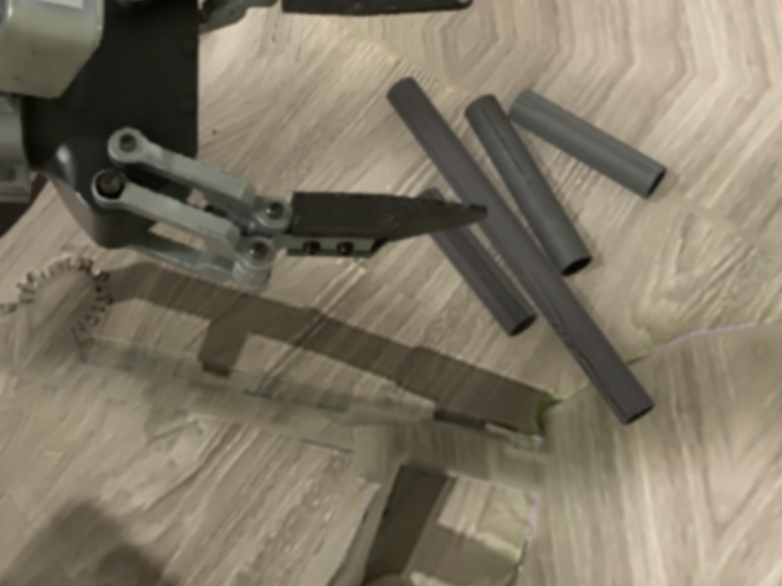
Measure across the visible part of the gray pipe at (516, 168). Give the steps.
Real size ≈ 15.6 cm
Edges: (475, 99), (578, 270)
Apparent size = √((578 - 475)² + (270 - 99)²) = 200 px
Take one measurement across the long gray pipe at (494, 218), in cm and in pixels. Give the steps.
Real size ≈ 32.1 cm
Edges: (395, 84), (641, 417)
Apparent size = √((641 - 395)² + (417 - 84)²) = 414 px
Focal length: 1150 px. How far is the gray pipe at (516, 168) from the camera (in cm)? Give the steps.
Distance from the camera = focal length · real size / apparent size = 1150 · 15.6 / 200 = 89.7 cm
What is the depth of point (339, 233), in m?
0.331
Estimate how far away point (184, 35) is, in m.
0.343
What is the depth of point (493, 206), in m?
0.868
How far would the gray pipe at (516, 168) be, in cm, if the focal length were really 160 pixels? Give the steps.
Distance from the camera = focal length · real size / apparent size = 160 · 15.6 / 200 = 12.5 cm
